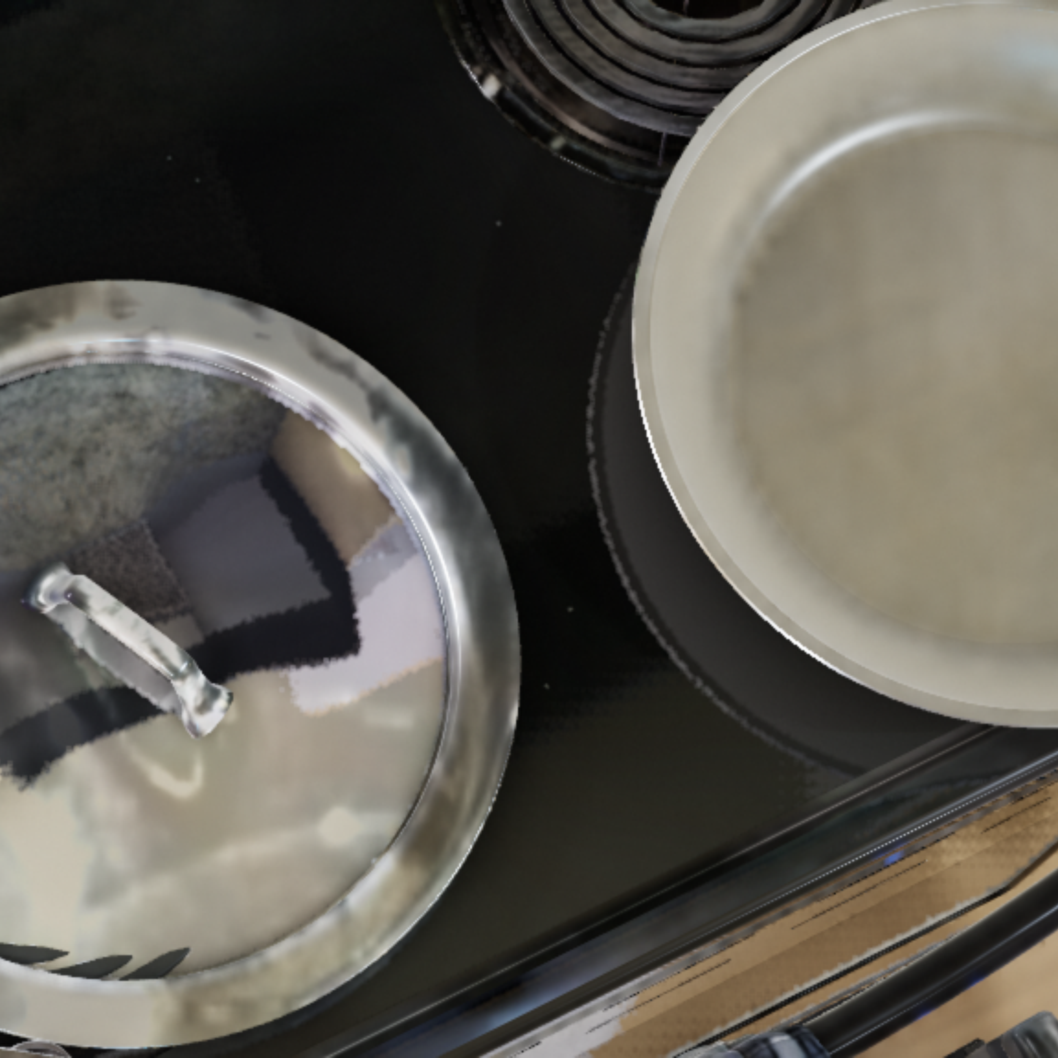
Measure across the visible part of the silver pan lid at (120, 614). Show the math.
Actual size ≈ 31.1 cm
Edges: (120, 279), (120, 1048)
Apparent size = 1048 − 279 = 769 px
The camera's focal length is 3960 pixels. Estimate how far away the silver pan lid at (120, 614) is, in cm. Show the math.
Distance = focal length × actual size / apparent size = 3960 × 31.1 / 769 = 160.2 cm
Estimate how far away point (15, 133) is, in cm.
163.8
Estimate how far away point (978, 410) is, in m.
1.633
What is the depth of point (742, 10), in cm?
172.2
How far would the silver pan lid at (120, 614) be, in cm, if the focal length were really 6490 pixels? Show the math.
Distance = focal length × actual size / apparent size = 6490 × 31.1 / 769 = 262.5 cm
